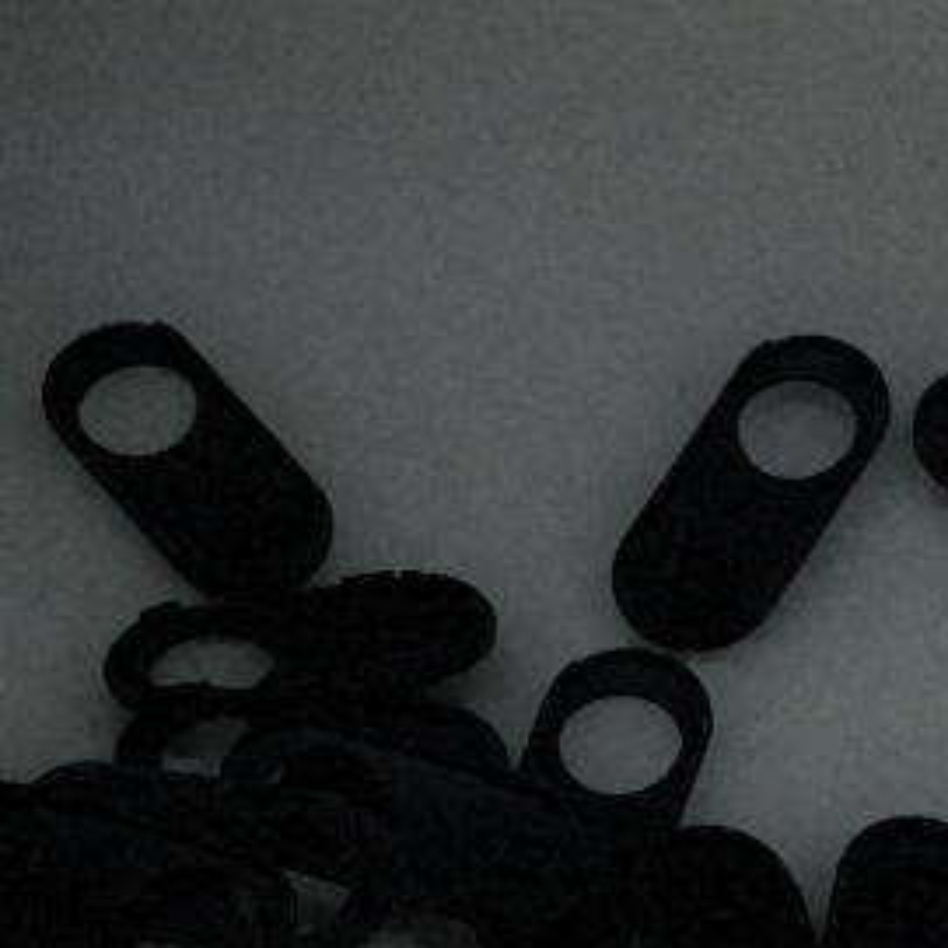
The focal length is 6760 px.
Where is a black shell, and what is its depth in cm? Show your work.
Location: (456, 634)
Edges: (102, 671), (495, 615)
Span in pixels = √((495 - 102)² + (671 - 615)²) = 397 px
True span ≈ 3.3 cm
Distance from the camera = focal length × true span / span in pixels = 6760 × 3.3 / 397 = 56.2 cm
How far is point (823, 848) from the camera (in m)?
0.552
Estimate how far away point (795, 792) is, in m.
0.555
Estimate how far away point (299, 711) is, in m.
0.547
